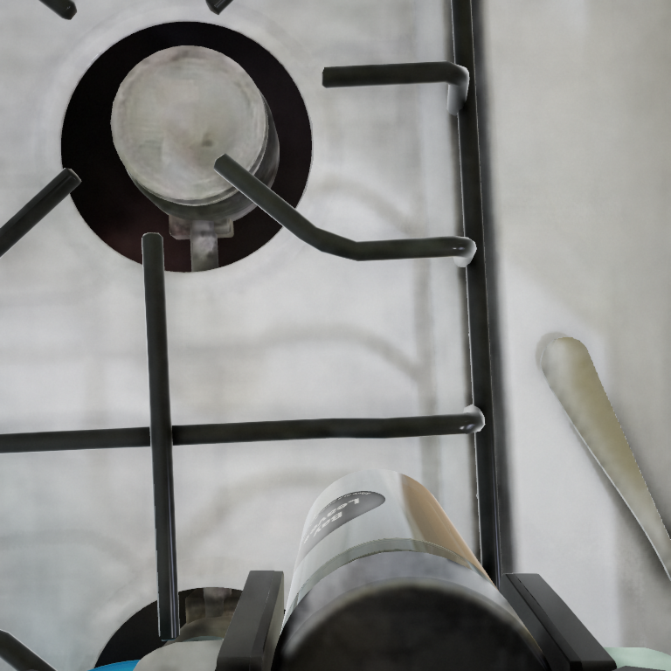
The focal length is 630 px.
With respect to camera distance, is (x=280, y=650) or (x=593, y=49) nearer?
(x=280, y=650)

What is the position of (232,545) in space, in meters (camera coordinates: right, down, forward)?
(-0.041, 0.085, 0.255)

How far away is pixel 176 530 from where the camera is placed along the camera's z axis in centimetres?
25.5

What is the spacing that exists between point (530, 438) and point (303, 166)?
0.560ft

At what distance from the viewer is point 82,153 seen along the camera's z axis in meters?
0.31

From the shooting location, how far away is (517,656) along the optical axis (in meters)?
0.09

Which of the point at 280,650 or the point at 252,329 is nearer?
the point at 280,650

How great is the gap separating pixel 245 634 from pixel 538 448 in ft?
0.53

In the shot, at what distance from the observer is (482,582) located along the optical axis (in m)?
0.10

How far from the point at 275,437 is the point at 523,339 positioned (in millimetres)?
97

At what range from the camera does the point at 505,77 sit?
0.23 m

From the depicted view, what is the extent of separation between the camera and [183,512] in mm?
255

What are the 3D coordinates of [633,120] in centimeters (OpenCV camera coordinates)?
(11.0, -7.9, 23.3)

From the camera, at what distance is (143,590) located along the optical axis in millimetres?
252

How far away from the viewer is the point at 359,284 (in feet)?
0.84

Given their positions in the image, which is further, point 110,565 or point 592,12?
point 110,565

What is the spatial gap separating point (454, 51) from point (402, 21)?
37mm
